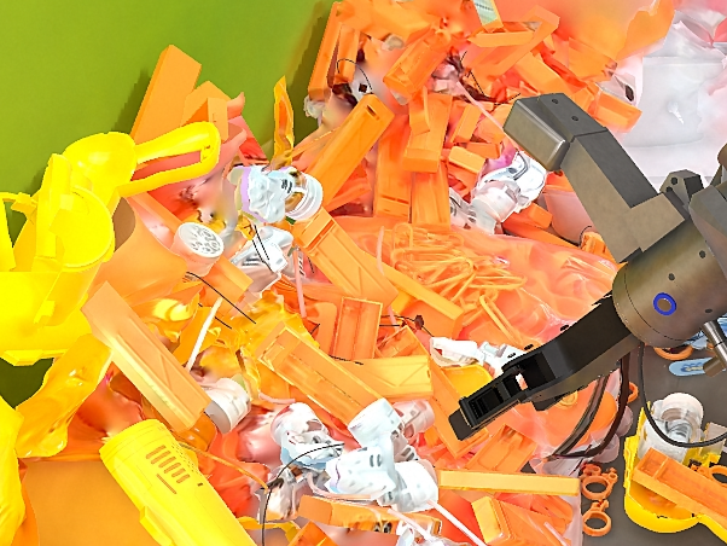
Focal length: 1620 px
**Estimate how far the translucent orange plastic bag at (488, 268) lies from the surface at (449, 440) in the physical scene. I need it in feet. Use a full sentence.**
The distance from the surface at (449, 440) to the translucent orange plastic bag at (488, 268) is 0.6 ft.

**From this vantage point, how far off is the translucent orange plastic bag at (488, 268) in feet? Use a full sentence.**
Relative to the camera, the translucent orange plastic bag at (488, 268) sits at a depth of 4.5 ft.

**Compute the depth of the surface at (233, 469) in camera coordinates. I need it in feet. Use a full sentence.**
From the lens, the surface at (233, 469) is about 3.7 ft away.

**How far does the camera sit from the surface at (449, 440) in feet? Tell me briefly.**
The depth of the surface at (449, 440) is 4.1 ft.

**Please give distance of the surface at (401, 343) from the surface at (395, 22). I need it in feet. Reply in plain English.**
Straight-line distance, the surface at (401, 343) to the surface at (395, 22): 1.2 ft.

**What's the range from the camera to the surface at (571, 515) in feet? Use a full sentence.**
Seen from the camera, the surface at (571, 515) lies at a depth of 4.1 ft.

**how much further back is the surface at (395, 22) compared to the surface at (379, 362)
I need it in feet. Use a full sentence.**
The surface at (395, 22) sits deeper in the scene than the surface at (379, 362), by 1.0 ft.

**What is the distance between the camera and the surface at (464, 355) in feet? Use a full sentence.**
From the viewpoint of this photo, the surface at (464, 355) is 4.1 ft away.

